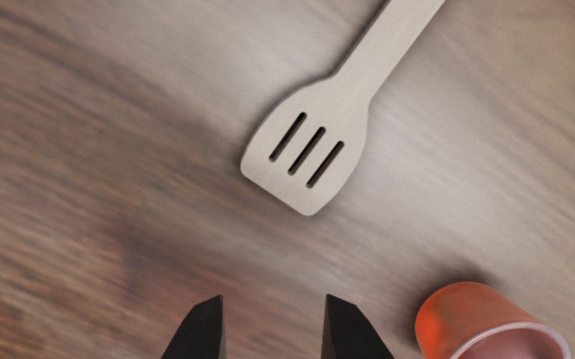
depth from camera for the point at 419,338
(Unit: cm)
It's about 20.6 centimetres away.
Quick check: how far is the slotted wooden utensil near 375,63 from the point at 213,17 (cm)?
About 6.5 centimetres, straight-line.
The slotted wooden utensil near 375,63 is how far from the camera (cm)?
Roughly 16.1 centimetres from the viewpoint.
Can you tell how far the point at 439,203 is from the camera (cm)?
It's roughly 19.7 centimetres from the lens.
